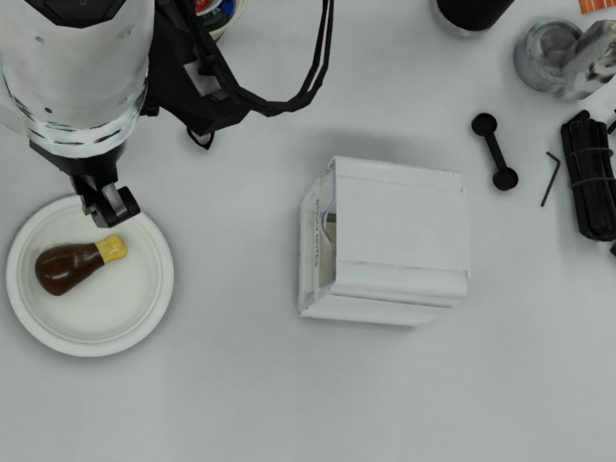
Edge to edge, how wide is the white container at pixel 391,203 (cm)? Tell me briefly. The white container at pixel 391,203 is roughly 15.1 centimetres across.
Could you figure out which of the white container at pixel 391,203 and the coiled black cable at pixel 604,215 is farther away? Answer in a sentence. Out of the white container at pixel 391,203 and the coiled black cable at pixel 604,215, the one further from the camera is the coiled black cable.
